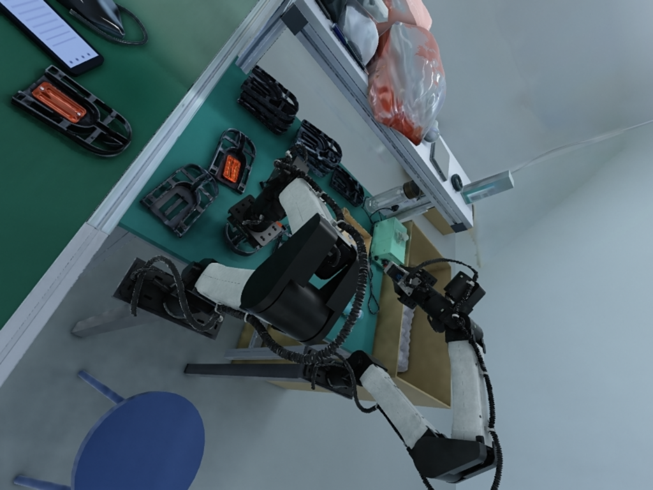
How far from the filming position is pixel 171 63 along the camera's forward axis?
0.774 metres

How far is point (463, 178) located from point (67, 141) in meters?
1.060

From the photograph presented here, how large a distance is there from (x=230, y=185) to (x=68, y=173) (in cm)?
31.4

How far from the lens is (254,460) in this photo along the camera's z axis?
1569 mm

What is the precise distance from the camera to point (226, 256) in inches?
29.44

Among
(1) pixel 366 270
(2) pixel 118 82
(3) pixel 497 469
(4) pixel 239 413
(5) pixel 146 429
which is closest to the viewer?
(1) pixel 366 270

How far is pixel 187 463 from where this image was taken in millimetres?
933

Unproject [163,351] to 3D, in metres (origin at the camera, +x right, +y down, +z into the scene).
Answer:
(-0.702, 0.460, 1.391)

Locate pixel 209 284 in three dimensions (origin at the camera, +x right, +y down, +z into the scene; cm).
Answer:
(-17.9, 6.0, 49.3)

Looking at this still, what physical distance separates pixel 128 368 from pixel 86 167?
100.2 centimetres

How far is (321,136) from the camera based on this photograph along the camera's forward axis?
1009 millimetres

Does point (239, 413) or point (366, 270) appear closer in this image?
point (366, 270)

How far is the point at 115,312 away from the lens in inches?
33.73

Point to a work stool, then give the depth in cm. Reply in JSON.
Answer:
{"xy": [141, 427], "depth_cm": 87.4}

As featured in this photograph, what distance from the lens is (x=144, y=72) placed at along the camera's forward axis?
71.8cm

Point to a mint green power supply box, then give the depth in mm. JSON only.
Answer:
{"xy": [386, 250], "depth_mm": 1126}

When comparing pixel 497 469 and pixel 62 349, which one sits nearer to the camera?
pixel 497 469

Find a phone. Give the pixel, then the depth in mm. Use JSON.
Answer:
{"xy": [75, 59], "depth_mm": 610}

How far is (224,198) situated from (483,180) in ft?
2.526

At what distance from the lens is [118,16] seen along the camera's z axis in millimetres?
688
